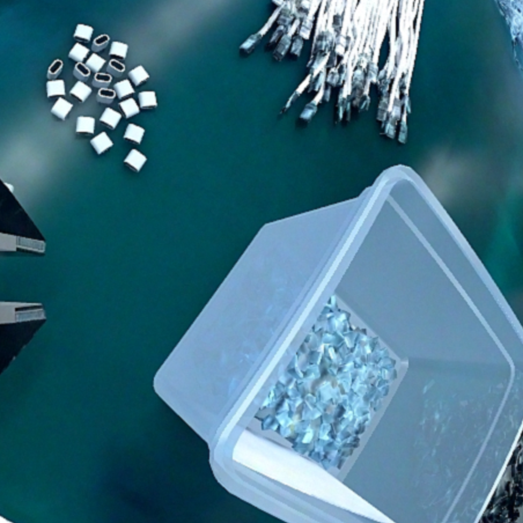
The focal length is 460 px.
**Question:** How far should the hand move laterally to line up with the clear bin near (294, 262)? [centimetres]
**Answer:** right: 10.6 centimeters

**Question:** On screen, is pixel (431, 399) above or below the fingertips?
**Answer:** below

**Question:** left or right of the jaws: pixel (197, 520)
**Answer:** right

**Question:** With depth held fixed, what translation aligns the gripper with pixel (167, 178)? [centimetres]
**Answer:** right: 3.1 centimeters, then up: 6.5 centimeters

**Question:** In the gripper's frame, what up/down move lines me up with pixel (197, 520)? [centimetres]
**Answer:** down: 16.3 centimeters

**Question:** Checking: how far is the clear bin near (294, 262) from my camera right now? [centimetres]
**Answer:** 22.5 centimeters

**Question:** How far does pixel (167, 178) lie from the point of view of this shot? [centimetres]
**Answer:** 28.3 centimeters

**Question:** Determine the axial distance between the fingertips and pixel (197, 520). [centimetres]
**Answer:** 13.7 centimeters

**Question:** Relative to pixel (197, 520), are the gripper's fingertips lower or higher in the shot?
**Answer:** higher

